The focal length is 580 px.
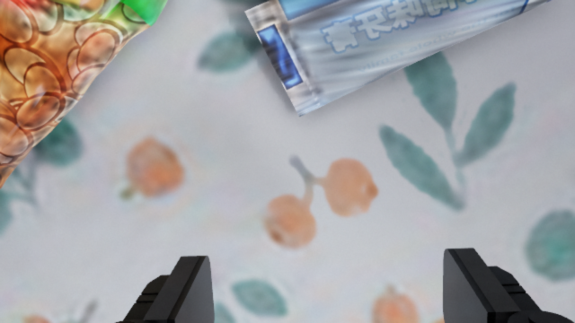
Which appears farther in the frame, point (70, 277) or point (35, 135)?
point (70, 277)

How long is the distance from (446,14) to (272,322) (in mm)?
151

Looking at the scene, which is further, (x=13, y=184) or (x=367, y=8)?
(x=13, y=184)

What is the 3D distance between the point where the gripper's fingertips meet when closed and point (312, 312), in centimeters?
11.3

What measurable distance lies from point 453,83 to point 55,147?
0.556 ft

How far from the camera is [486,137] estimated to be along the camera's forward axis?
0.783 feet

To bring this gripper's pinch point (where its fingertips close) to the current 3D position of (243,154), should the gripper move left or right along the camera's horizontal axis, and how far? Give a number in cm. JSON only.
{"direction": "left", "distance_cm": 2.9}

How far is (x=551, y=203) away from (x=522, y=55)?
0.064 metres

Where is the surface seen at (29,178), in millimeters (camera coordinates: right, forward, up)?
(-113, 252, -8)

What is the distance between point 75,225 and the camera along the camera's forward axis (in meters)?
0.256

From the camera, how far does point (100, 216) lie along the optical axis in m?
0.254

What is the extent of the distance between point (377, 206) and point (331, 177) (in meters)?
0.024

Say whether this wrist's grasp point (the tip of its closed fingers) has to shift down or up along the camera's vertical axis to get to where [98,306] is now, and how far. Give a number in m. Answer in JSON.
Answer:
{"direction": "down", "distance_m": 0.033}

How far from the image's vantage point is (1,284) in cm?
26.4

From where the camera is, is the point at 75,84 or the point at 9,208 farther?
the point at 9,208

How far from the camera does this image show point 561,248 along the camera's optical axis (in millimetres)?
247

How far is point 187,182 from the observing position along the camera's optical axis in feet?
0.817

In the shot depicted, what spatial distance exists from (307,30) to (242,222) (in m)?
0.088

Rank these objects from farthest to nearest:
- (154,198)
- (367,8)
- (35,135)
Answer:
(154,198) > (35,135) > (367,8)

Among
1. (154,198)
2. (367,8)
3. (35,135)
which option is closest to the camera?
(367,8)

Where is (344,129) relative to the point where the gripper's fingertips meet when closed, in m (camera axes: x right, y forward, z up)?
(0.013, 0.089, 0.047)

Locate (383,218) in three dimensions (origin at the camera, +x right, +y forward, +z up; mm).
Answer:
(41, 248, -24)

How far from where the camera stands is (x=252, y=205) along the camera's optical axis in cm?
25.0

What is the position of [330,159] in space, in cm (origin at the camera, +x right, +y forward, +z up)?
(1.8, 24.4, 0.1)

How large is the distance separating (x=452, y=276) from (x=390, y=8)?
0.349ft

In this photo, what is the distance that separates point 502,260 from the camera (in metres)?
0.250

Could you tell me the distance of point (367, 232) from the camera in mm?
250
